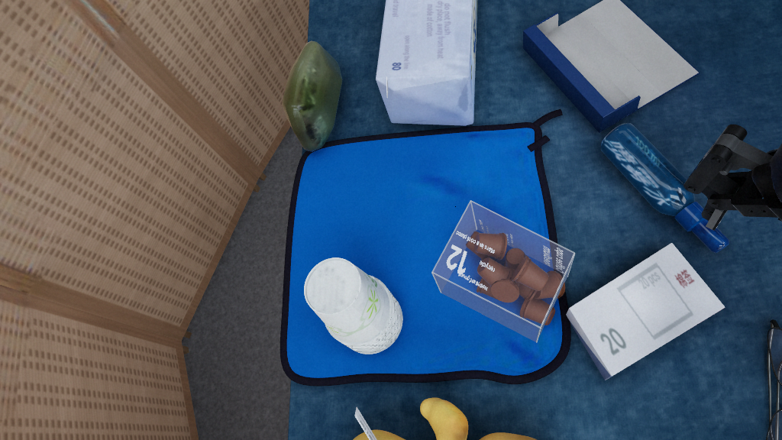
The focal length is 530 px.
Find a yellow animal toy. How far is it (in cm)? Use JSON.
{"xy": [438, 415], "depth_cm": 49.1}
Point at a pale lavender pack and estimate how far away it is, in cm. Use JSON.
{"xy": [428, 92], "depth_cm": 60.1}
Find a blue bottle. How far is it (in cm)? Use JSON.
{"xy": [633, 160], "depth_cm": 57.2}
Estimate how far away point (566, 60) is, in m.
0.641
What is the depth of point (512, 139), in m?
0.651
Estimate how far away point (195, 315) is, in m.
1.481
